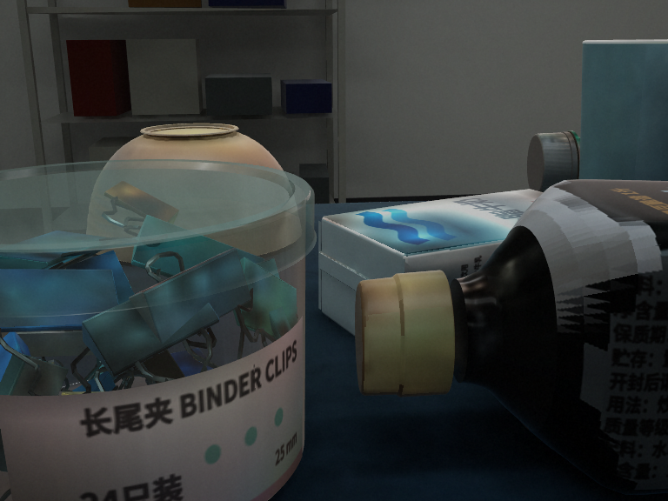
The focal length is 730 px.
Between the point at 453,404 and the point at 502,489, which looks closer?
the point at 502,489

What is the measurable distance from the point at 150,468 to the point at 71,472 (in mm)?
15

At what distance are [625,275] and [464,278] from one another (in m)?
0.043

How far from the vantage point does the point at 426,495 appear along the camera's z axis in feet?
0.571

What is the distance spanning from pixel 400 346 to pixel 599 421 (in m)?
0.047

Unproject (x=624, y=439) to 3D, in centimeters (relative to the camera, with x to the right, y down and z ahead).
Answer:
(6.4, 4.2, 16.2)

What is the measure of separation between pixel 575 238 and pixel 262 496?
9.2cm

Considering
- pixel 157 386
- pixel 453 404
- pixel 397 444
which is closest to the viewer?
pixel 157 386

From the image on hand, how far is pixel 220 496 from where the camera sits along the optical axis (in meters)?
0.155

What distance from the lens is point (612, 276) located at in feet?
0.509

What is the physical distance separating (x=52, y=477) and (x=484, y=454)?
107mm

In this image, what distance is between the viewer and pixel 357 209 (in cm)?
46.7

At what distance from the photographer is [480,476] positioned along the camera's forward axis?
0.181 meters

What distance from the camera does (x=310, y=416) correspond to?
0.211 m

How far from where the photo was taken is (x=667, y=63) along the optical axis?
0.311 meters

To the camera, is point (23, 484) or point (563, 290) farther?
point (563, 290)

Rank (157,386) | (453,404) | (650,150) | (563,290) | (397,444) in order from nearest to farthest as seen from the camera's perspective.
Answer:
1. (157,386)
2. (563,290)
3. (397,444)
4. (453,404)
5. (650,150)

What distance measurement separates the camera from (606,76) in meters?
0.331

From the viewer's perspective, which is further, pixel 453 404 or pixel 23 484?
pixel 453 404

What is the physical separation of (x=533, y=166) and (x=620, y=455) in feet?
1.038

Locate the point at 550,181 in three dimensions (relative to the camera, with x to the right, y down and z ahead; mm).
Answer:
(130, -42, 439)

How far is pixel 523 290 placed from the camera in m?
0.171

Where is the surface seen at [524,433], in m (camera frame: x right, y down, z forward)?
(0.053, 0.050, 0.201)
